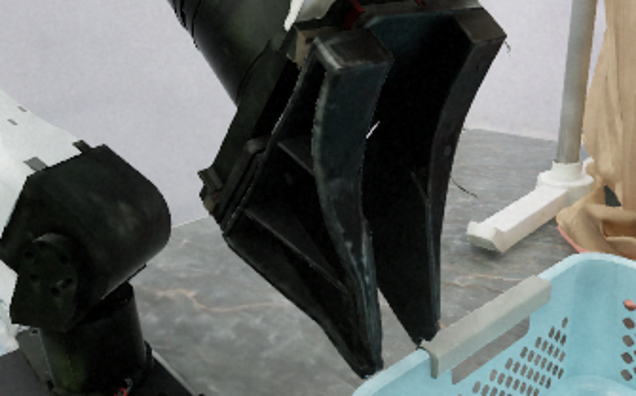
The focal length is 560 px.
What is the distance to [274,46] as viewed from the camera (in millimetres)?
172

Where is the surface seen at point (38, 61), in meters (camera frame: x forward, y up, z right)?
(0.584, 0.144, -0.297)

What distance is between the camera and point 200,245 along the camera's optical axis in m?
0.592

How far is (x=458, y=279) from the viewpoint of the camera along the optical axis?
19.74 inches

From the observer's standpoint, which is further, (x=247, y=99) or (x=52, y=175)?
(x=52, y=175)

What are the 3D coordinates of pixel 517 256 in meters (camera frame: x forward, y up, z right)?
(0.538, -0.057, 0.187)

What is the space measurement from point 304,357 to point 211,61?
0.251m

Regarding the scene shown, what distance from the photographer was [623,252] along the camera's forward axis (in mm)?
454

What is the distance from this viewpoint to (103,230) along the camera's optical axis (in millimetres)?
285

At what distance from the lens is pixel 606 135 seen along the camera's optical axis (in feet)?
1.964

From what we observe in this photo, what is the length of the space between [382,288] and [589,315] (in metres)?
0.179

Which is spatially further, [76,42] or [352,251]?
[76,42]

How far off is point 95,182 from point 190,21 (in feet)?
0.418

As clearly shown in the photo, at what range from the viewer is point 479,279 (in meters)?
0.500

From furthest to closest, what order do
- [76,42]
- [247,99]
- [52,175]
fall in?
[76,42] → [52,175] → [247,99]

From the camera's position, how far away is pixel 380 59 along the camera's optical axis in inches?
6.30

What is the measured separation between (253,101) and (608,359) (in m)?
0.293

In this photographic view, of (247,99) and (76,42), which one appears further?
(76,42)

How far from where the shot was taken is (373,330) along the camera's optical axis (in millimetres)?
203

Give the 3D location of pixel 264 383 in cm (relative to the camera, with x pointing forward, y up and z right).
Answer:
(37.4, -12.8, -3.7)

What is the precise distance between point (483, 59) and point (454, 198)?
0.508m

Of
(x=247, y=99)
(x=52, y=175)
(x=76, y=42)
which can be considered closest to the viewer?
(x=247, y=99)

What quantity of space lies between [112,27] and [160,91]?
91 millimetres
